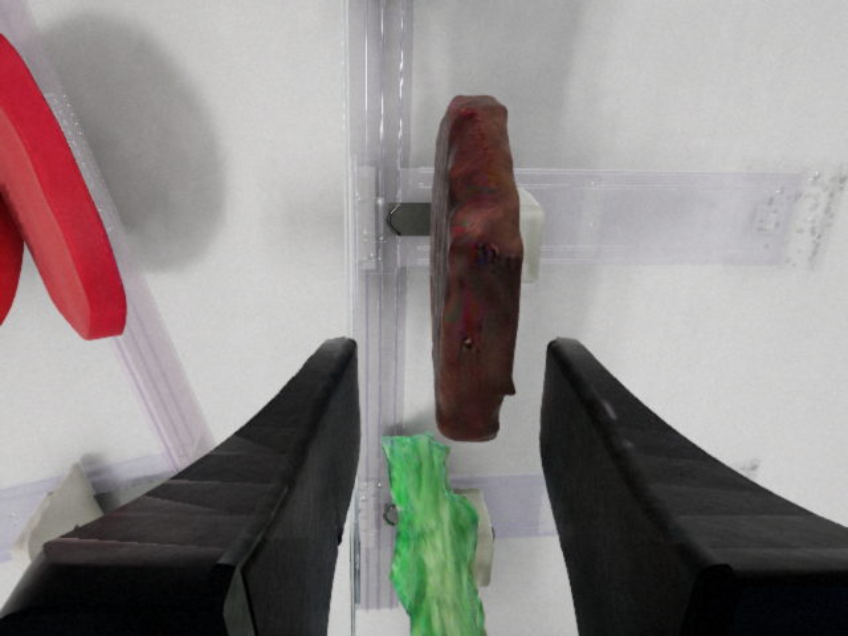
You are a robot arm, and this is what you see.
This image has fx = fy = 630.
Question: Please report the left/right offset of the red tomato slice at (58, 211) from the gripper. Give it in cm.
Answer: Looks like 8.3 centimetres left.

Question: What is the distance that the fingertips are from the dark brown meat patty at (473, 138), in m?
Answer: The dark brown meat patty at (473, 138) is 0.054 metres away.

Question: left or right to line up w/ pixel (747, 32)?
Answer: Right for pixel (747, 32).

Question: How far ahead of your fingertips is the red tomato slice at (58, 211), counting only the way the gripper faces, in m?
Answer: Around 0.026 metres forward.

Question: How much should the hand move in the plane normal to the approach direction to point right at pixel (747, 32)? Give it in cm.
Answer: In the end effector's frame, pointing the fingers straight at pixel (747, 32) calls for a shift of 9.9 centimetres right and 5.1 centimetres up.

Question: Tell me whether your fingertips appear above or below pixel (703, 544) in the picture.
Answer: The fingertips appear above pixel (703, 544) in the picture.

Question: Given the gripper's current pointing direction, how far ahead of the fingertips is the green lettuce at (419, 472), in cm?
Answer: Roughly 7.6 centimetres ahead of the tips.

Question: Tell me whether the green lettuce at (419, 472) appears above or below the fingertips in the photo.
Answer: The green lettuce at (419, 472) appears below the fingertips in the photo.

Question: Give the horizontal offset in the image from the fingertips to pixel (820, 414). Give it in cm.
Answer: About 16.4 centimetres right, I think.

